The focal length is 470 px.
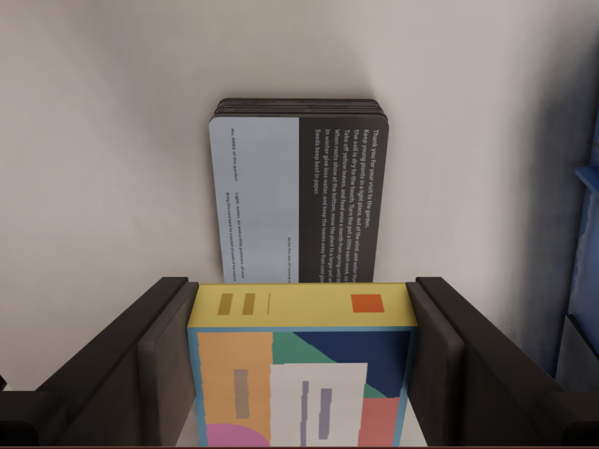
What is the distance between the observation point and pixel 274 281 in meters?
0.170

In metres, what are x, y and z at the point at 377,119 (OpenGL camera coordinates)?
(0.023, 0.031, -0.139)

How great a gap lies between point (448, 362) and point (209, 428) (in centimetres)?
6.9

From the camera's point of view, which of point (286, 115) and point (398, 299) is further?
point (286, 115)

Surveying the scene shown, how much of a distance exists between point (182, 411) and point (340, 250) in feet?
0.262

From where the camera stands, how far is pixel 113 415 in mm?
72

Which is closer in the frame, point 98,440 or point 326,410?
point 98,440

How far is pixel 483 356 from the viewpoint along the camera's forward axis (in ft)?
0.246

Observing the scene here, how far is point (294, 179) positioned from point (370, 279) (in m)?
0.048

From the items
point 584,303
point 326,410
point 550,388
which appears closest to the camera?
point 550,388

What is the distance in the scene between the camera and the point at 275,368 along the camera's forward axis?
11.0 centimetres

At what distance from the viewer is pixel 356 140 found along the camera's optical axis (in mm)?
142

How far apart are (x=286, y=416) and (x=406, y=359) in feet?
0.114

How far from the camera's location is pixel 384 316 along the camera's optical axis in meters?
0.106

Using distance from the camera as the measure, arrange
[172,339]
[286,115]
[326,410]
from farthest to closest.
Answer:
1. [286,115]
2. [326,410]
3. [172,339]

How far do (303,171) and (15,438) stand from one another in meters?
0.109

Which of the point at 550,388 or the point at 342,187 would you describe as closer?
the point at 550,388

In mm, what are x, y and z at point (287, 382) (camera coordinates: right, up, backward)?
(-3, -38, -112)

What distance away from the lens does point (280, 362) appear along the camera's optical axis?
0.357 ft

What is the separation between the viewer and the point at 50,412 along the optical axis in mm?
55

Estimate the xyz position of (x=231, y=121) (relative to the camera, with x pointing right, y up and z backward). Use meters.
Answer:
(-0.020, 0.031, -0.139)

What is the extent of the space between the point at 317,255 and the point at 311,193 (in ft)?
0.080

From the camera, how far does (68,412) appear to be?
6.0 cm
